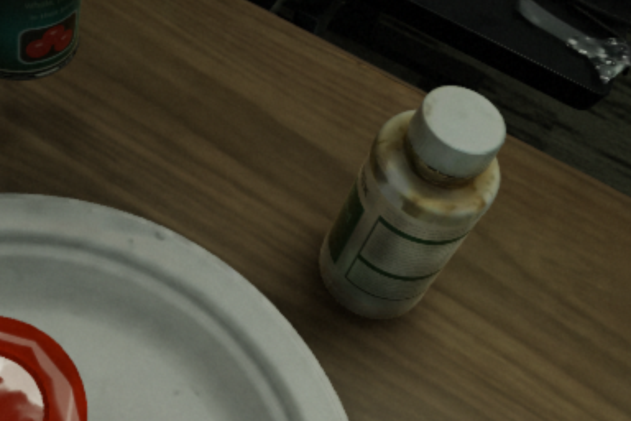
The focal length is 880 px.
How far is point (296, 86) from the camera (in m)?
0.392
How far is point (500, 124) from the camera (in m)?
0.267
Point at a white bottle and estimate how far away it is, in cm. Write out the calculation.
Pixel: (367, 272)
Opposite edges: (348, 191), (455, 251)
Size in the image = √((455 − 348)² + (251 − 191)²) = 123 px
Physical size ≈ 4.1 cm
Distance = focal length × physical size ÷ size in the image = 880 × 4.1 ÷ 123 = 29.3 cm
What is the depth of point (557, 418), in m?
0.313
